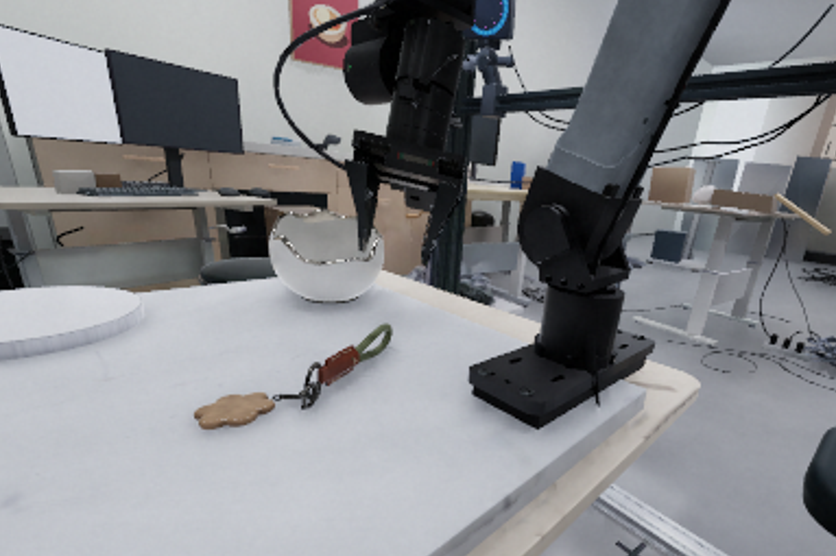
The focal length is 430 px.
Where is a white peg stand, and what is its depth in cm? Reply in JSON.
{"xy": [25, 325], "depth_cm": 35.0}
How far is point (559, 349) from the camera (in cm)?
33.9
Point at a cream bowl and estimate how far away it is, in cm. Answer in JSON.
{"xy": [324, 249], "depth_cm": 58.4}
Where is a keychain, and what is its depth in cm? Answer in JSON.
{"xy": [254, 406], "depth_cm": 28.2}
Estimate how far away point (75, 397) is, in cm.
28.6
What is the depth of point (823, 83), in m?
0.67
